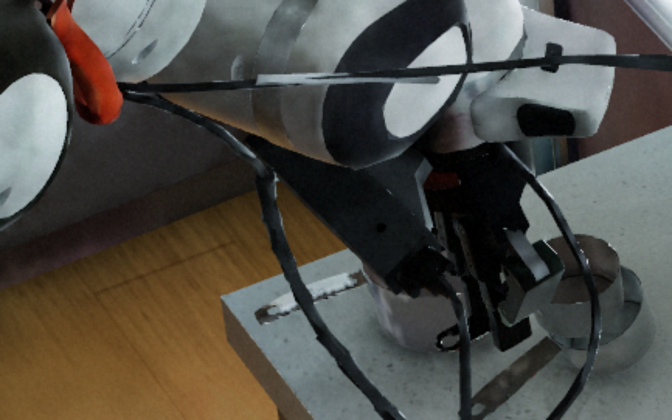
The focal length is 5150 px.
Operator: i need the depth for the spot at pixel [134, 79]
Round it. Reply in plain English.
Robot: The camera is 247 centimetres from the spot at pixel [134, 79].
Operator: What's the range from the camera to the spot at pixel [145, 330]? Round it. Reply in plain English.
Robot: Approximately 448 centimetres.
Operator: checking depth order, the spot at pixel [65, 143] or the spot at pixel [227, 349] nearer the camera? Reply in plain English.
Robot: That would be the spot at pixel [65, 143].
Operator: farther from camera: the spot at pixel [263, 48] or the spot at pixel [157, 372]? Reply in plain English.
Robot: My answer is the spot at pixel [157, 372].
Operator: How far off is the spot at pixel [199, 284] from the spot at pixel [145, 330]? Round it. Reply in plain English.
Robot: My estimate is 7 centimetres.
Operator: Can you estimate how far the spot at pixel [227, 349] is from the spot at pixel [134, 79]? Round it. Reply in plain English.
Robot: It's about 199 centimetres.
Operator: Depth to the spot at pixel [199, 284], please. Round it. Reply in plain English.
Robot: I'd say 452 centimetres.
